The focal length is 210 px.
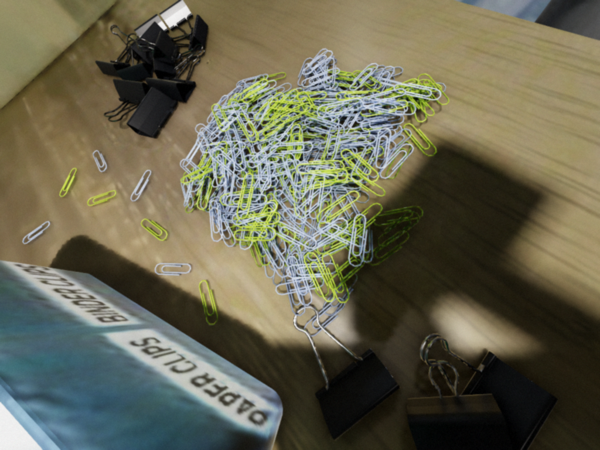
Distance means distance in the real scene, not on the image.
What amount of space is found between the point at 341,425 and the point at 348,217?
112mm

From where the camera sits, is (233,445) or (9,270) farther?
(9,270)

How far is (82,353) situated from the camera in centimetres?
8.4

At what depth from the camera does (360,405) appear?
0.352 feet

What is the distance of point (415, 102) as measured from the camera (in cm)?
14.9

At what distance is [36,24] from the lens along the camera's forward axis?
0.261m

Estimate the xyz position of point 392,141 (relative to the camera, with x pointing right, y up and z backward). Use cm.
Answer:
(6.6, 5.9, -15.2)

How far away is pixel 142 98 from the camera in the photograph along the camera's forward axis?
0.713 ft

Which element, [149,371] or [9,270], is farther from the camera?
[9,270]

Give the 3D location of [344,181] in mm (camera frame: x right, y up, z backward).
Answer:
(29, 28, -138)

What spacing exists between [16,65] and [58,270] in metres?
0.323

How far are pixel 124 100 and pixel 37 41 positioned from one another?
0.180 m

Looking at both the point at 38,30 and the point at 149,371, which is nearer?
the point at 149,371

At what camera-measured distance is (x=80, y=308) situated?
0.378ft

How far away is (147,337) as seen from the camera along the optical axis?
0.386ft

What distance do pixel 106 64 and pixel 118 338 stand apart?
0.975 feet

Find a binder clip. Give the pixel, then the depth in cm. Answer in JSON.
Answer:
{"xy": [479, 432], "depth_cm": 8.6}

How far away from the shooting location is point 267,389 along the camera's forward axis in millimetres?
120
